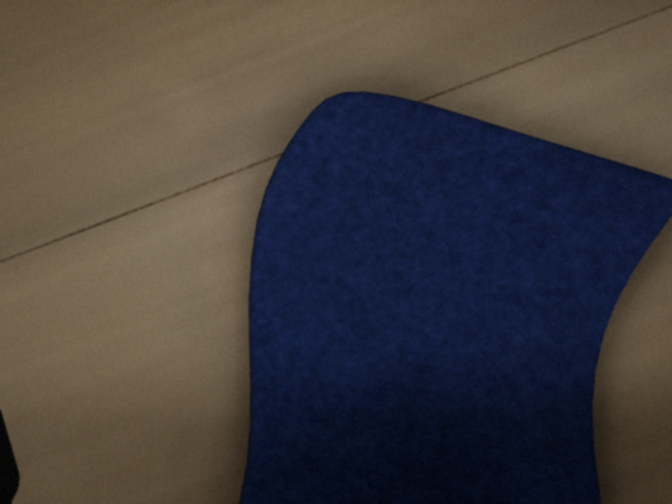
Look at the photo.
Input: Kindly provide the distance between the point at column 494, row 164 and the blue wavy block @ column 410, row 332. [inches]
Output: The distance from the point at column 494, row 164 to the blue wavy block @ column 410, row 332 is 1.4 in.
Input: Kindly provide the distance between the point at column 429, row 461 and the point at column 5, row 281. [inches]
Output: The distance from the point at column 429, row 461 to the point at column 5, row 281 is 3.9 in.
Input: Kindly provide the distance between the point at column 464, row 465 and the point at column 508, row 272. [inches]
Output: The distance from the point at column 464, row 465 to the point at column 508, row 272 is 1.4 in.
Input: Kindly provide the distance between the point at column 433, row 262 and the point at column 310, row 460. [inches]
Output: The distance from the point at column 433, row 262 to the point at column 310, row 460 is 1.7 in.
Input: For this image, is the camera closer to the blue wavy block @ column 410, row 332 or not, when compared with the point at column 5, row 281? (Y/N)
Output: Y.
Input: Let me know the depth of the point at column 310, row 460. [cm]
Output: Looking through the camera, the point at column 310, row 460 is about 13.7 cm away.
